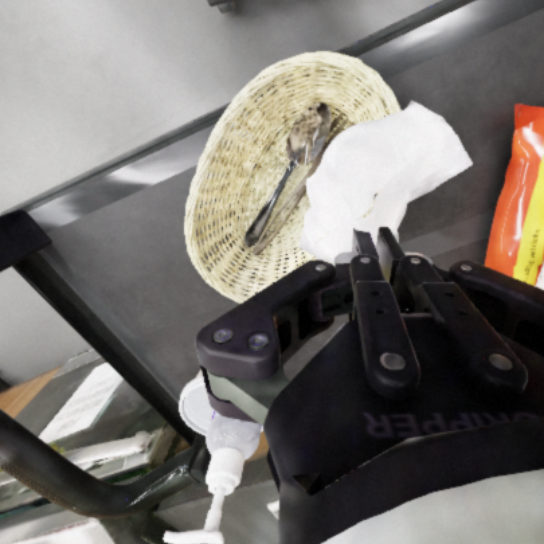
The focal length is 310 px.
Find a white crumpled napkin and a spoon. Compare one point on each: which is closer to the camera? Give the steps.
White crumpled napkin: pixel (434, 149), depth ≈ 15.5 cm
Spoon: pixel (304, 145), depth ≈ 28.7 cm
Depths: 15.5 < 28.7
Answer: white crumpled napkin
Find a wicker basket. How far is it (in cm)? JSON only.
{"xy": [357, 94], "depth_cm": 24.5}
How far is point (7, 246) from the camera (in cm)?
29.6
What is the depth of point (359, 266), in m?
0.120
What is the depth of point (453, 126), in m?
0.288
